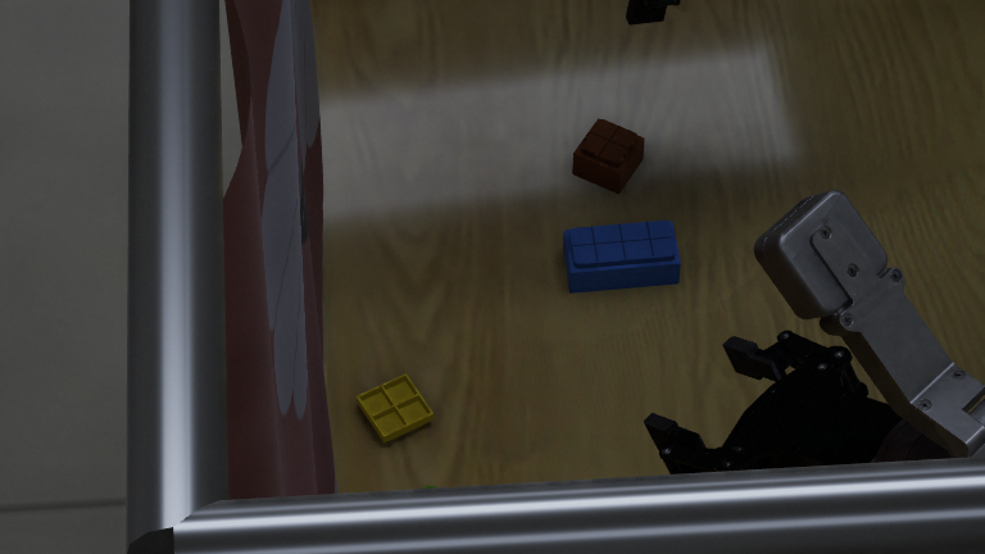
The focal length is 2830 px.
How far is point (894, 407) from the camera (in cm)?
121.4
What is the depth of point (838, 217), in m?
1.201
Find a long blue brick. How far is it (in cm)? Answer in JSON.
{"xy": [611, 251], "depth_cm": 161.3}
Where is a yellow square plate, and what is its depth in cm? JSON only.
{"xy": [385, 408], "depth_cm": 156.8}
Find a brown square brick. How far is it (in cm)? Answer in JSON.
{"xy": [612, 167], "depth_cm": 165.8}
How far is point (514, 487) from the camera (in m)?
0.490
